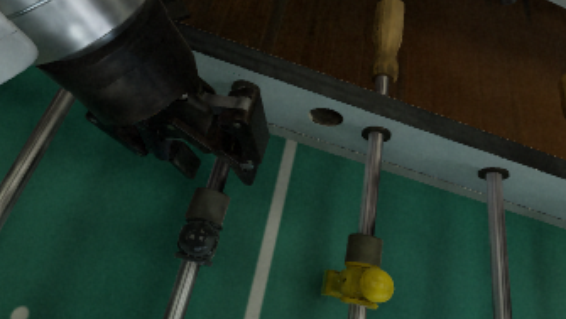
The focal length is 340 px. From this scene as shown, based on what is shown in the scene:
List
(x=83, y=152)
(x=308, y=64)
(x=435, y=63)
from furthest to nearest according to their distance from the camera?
(x=435, y=63) > (x=308, y=64) > (x=83, y=152)

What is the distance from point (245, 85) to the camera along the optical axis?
0.33 metres

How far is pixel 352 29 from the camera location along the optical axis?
153.1 cm

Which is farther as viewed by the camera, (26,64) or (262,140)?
(262,140)

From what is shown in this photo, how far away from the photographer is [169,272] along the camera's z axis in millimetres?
343

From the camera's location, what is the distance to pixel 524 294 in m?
0.45

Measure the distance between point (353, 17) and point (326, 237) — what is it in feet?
4.65

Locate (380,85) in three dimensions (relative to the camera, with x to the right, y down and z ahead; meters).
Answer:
(0.113, -0.088, 0.387)

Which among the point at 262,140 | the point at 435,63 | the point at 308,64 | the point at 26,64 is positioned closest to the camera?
the point at 26,64

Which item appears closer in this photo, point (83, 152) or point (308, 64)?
point (83, 152)

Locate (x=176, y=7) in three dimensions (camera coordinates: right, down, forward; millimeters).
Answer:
(-393, -569, 1208)

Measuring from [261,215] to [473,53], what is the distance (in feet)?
5.76

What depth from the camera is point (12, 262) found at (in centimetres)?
31.0

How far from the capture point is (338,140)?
0.41 m

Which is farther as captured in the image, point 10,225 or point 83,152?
point 83,152

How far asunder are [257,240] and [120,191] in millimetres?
154

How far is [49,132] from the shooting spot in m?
0.28

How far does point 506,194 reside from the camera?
448 millimetres

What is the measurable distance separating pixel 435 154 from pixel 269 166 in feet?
0.62

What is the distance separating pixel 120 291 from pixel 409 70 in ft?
5.00

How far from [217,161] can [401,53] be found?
148.9cm

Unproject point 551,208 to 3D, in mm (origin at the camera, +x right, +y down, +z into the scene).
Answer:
(351, 61, 456)

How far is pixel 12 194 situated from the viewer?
0.26 metres
